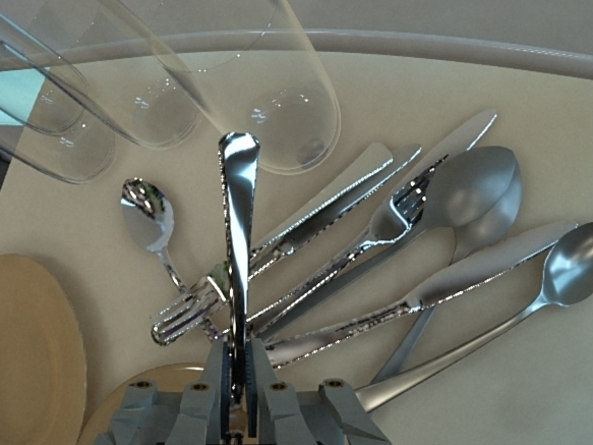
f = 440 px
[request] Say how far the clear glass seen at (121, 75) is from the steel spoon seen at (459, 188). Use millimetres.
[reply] 218 mm
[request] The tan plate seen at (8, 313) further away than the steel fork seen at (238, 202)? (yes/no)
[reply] yes
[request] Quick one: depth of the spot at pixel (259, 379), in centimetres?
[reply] 15.4 cm
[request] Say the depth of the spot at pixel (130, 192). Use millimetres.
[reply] 341 mm
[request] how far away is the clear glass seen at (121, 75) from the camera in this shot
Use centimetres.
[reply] 25.2 cm
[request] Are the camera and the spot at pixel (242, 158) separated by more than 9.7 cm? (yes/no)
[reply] yes
